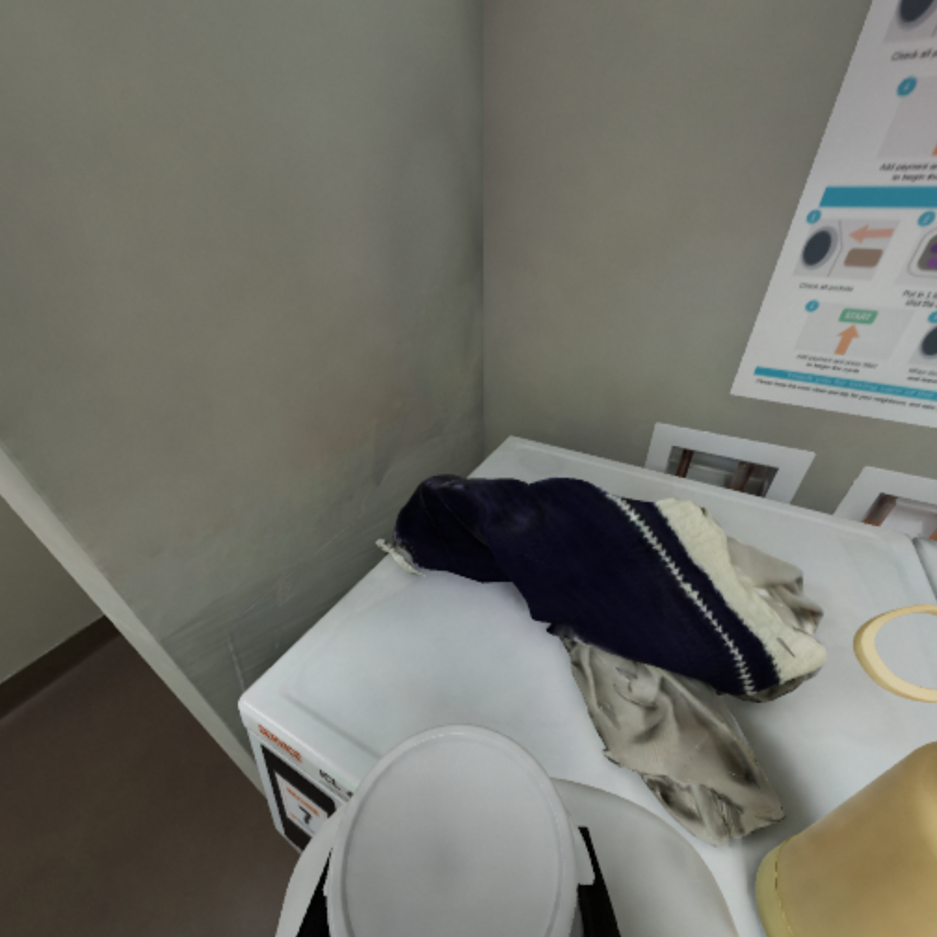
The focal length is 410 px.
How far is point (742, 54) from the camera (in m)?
0.542
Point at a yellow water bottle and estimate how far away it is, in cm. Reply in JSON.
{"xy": [908, 906], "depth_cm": 19.3}
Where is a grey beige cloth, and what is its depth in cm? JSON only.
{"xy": [673, 720], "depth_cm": 37.3}
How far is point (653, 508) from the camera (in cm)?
43.7
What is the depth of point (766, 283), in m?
0.653
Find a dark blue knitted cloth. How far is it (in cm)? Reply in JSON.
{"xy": [605, 593], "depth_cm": 42.3}
